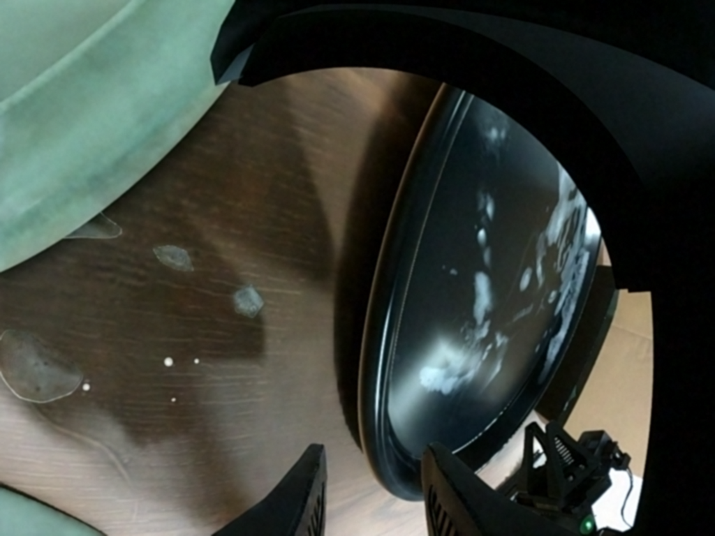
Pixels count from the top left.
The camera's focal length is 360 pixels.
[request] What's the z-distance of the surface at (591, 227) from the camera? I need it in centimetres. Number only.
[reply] 33.3
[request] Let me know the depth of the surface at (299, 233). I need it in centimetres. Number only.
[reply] 10.8
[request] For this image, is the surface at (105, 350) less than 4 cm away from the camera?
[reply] No.
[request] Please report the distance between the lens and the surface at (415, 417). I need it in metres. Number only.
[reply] 0.187
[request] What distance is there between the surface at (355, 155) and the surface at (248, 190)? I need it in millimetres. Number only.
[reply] 39
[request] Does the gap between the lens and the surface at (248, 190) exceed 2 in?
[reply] Yes.
